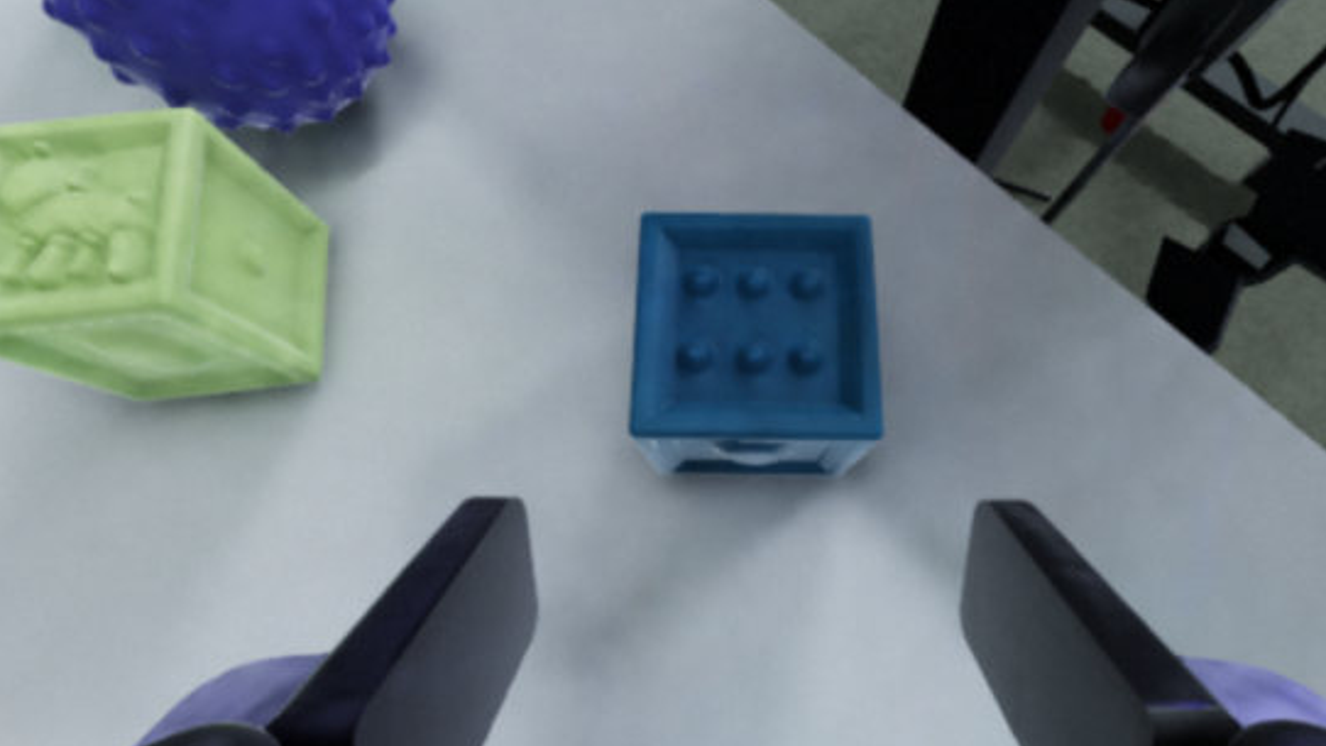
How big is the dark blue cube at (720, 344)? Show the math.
True size ~ 5.3 cm
Opposite edges: (634, 344), (878, 344)
Size in pixels = 878 - 634 = 244 px
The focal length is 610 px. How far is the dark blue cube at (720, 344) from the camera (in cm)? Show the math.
Depth = focal length * true size / size in pixels = 610 * 5.3 / 244 = 13.2 cm
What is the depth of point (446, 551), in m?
0.067
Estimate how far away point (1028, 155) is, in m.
0.956
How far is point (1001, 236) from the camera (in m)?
0.202
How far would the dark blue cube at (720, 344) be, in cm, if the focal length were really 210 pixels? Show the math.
Depth = focal length * true size / size in pixels = 210 * 5.3 / 244 = 4.6 cm
